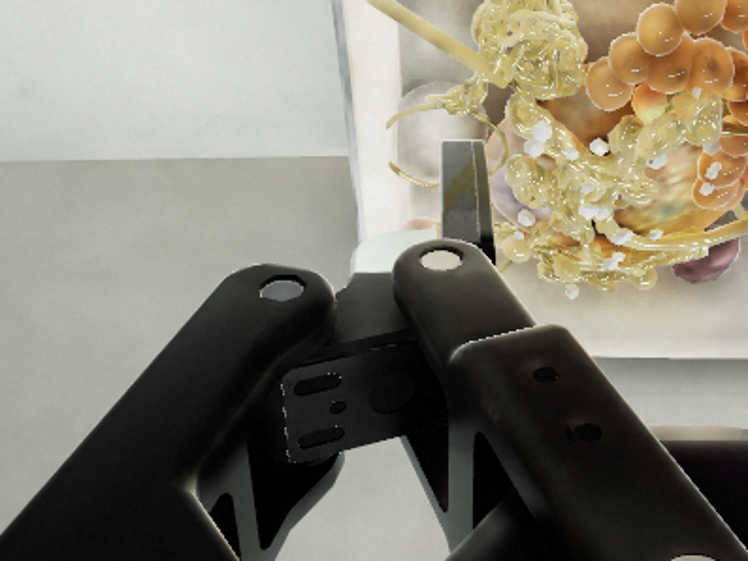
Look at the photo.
How far must the end effector travel sideways and vertically to aim directly at the surface at <4, 320>, in centimeters? Count left and down as positive. Answer: (13.6, 6.0)
left or right for the surface at <49, 125> Answer: left
How far is the surface at <4, 320> beyond where the jaws currently end, along the gripper axis, in centimeters? Answer: 5.2
